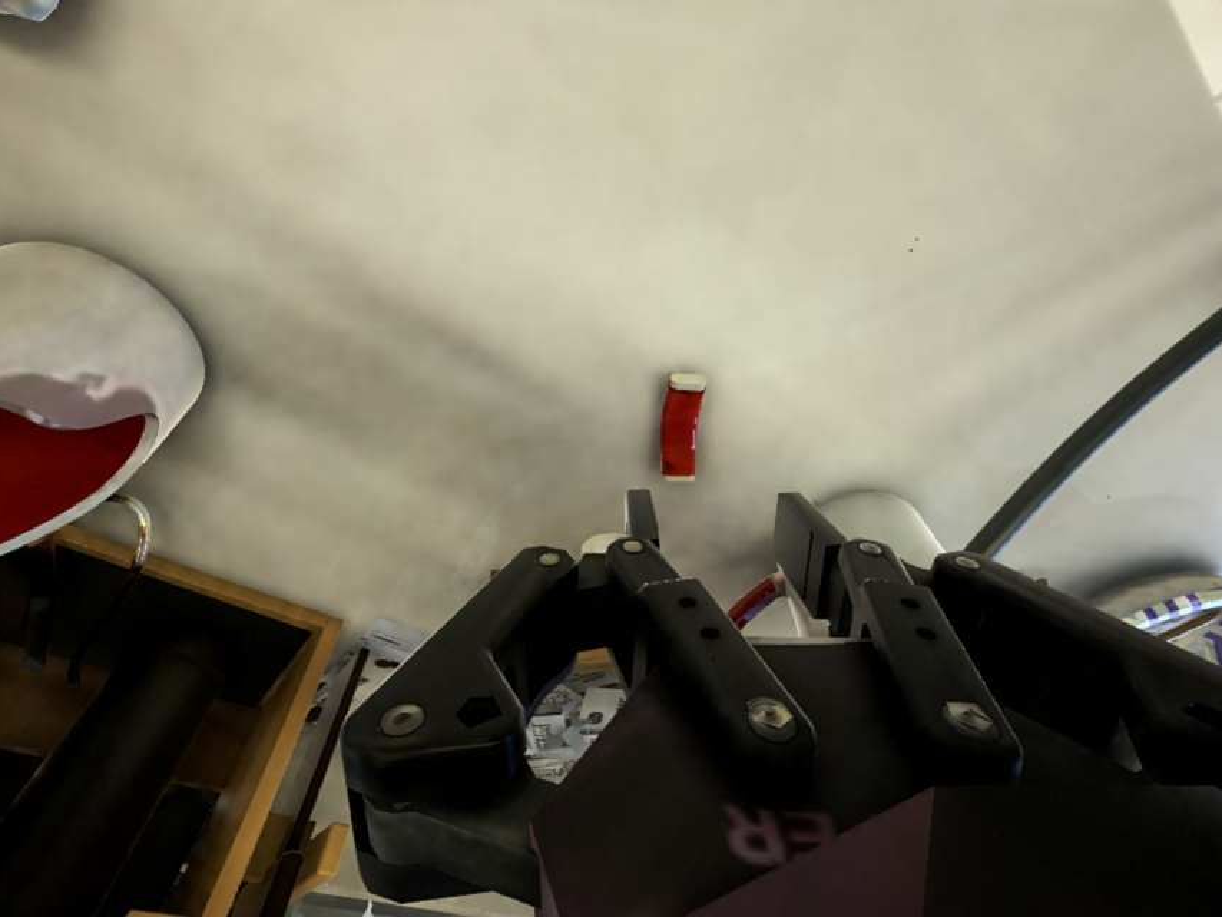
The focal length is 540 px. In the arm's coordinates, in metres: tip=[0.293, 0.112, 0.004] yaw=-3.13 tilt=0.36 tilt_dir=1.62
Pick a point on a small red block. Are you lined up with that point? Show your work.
Small red block: at (675, 404)
Where the gripper would land: (679, 397)
Error right in the image ≈ -0.001 m
Error up in the image ≈ -0.004 m
Image right, in the arm's axes = (cos(yaw), sin(yaw)) = (cos(-3.13), sin(-3.13)) = (-1.000, -0.012)
Image up, in the arm's axes = (-sin(yaw), cos(yaw)) = (0.012, -1.000)
Move = error right × image right + error up × image up = -0.001 × (-1.000, -0.012) + (-0.004) × (0.012, -1.000) = (0.001, 0.004) m
Target = tip + move = (0.293, 0.112) + (0.001, 0.004) = (0.294, 0.116) m
Length of the move = √(0.001² + 0.004²) = 0.004 m
Lined up (within 0.02 m)? 0.004 < 0.02, so yes
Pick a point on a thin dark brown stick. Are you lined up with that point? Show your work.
Thin dark brown stick: at (318, 760)
Where the gripper would land: (679, 397)
Error right in the image ≈ -0.177 m
Error up in the image ≈ -0.181 m
Image right, in the arm's axes = (cos(yaw), sin(yaw)) = (cos(-3.13), sin(-3.13)) = (-1.000, -0.012)
Image up, in the arm's axes = (-sin(yaw), cos(yaw)) = (0.012, -1.000)
Move = error right × image right + error up × image up = -0.177 × (-1.000, -0.012) + (-0.181) × (0.012, -1.000) = (0.175, 0.183) m
Target = tip + move = (0.293, 0.112) + (0.175, 0.183) = (0.468, 0.295) m
Length of the move = √(0.175² + 0.183²) = 0.253 m
Lined up (within 0.02 m)? 0.253 ≥ 0.02, so no
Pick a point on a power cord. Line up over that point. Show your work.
Power cord: at (1149, 378)
Where the gripper would land: (679, 397)
Error right in the image ≈ 0.141 m
Error up in the image ≈ 0.037 m
Image right, in the arm's axes = (cos(yaw), sin(yaw)) = (cos(-3.13), sin(-3.13)) = (-1.000, -0.012)
Image up, in the arm's axes = (-sin(yaw), cos(yaw)) = (0.012, -1.000)
Move = error right × image right + error up × image up = 0.141 × (-1.000, -0.012) + 0.037 × (0.012, -1.000) = (-0.141, -0.039) m
Target = tip + move = (0.293, 0.112) + (-0.141, -0.039) = (0.152, 0.073) m
Length of the move = √((-0.141)² + (-0.039)²) = 0.146 m
Lined up to begin with (within 0.02 m)? 0.146 ≥ 0.02, so no
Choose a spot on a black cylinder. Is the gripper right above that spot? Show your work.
Black cylinder: at (70, 847)
Where the gripper would land: (679, 397)
Error right in the image ≈ -0.257 m
Error up in the image ≈ -0.159 m
Image right, in the arm's axes = (cos(yaw), sin(yaw)) = (cos(-3.13), sin(-3.13)) = (-1.000, -0.012)
Image up, in the arm's axes = (-sin(yaw), cos(yaw)) = (0.012, -1.000)
Move = error right × image right + error up × image up = -0.257 × (-1.000, -0.012) + (-0.159) × (0.012, -1.000) = (0.255, 0.162) m
Target = tip + move = (0.293, 0.112) + (0.255, 0.162) = (0.548, 0.274) m
Length of the move = √(0.255² + 0.162²) = 0.302 m
Lined up (within 0.02 m)? 0.302 ≥ 0.02, so no
